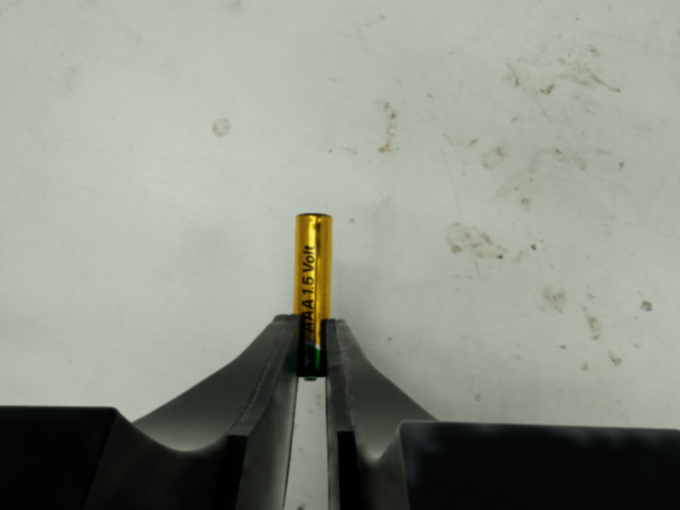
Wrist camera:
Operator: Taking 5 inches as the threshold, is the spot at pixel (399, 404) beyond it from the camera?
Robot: No.
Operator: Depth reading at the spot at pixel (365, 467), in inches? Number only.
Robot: 2.4
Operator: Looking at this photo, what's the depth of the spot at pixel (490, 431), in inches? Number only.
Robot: 1.4
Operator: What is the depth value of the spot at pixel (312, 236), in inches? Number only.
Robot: 5.8
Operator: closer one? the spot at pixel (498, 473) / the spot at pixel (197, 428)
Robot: spot at pixel (498, 473)
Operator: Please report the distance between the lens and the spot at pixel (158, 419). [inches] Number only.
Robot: 3.1
